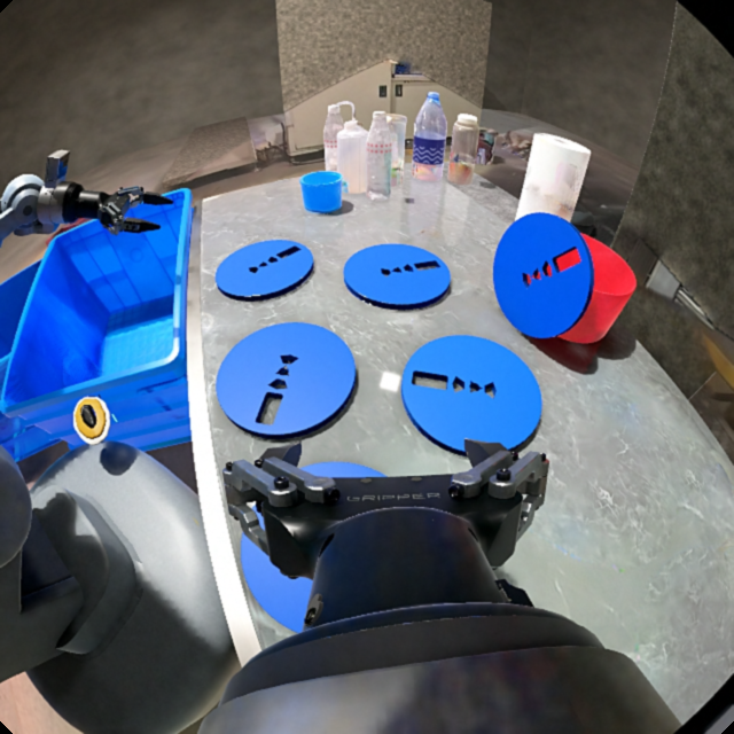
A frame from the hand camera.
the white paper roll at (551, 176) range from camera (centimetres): 55.6
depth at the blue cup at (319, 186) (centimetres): 67.9
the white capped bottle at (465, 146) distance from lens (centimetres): 78.2
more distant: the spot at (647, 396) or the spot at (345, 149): spot at (345, 149)
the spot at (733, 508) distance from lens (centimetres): 27.6
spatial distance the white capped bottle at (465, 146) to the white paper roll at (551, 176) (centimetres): 32.5
